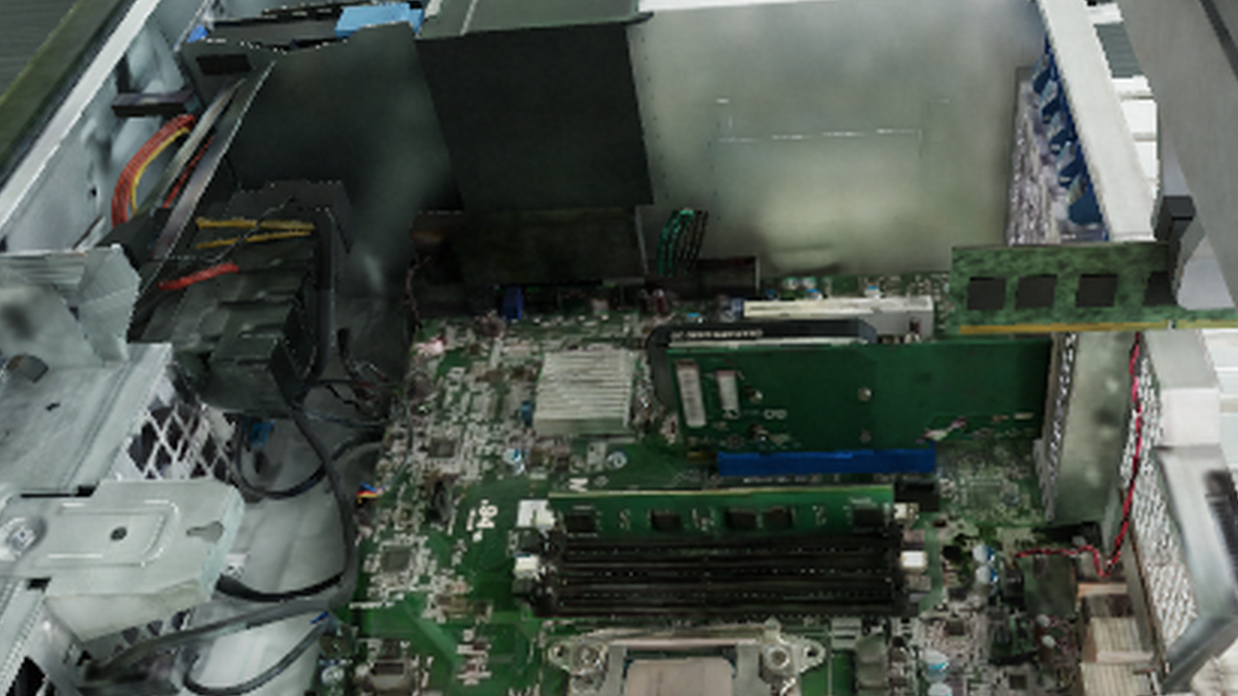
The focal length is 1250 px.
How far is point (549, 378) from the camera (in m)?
0.56
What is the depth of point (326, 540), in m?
0.54
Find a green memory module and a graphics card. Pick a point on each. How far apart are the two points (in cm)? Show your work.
Green memory module: pixel (1028, 299), depth ~ 33.6 cm
Graphics card: pixel (926, 387), depth ~ 48.6 cm
Gap in the image plane ~ 3.5 cm
Depth gap = 48.6 - 33.6 = 15.0 cm
Total distance = sqrt(gap in the image plane**2 + depth gap**2) = sqrt(3.5**2 + 15.0**2) = 15.4 cm
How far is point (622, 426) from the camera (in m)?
0.55
